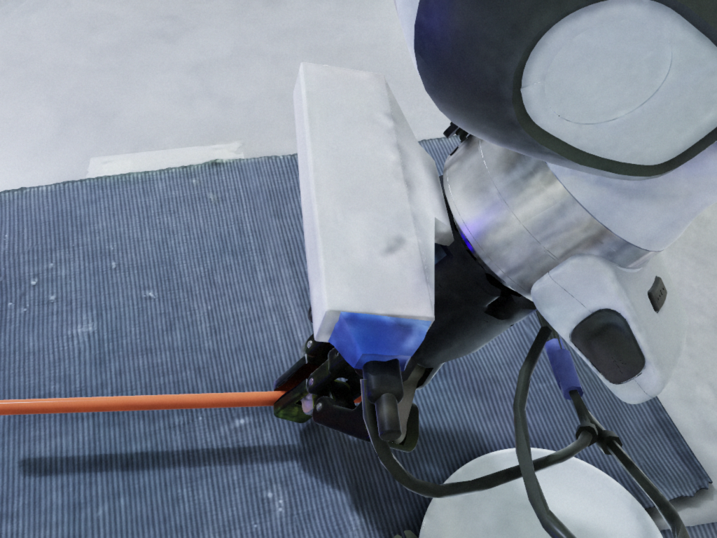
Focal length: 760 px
<question>Less than 0.2 m between the lens and the orange-red straw located at (x=237, y=401)?</question>
<answer>No</answer>
<question>The spot at pixel (x=213, y=161) is it farther from camera than the spot at pixel (x=171, y=388)?</question>
<answer>Yes</answer>
<question>how far apart the spot at pixel (x=213, y=161) and the orange-red straw located at (x=237, y=401)
Tell me briefly.</question>
<answer>Around 0.231 m.</answer>
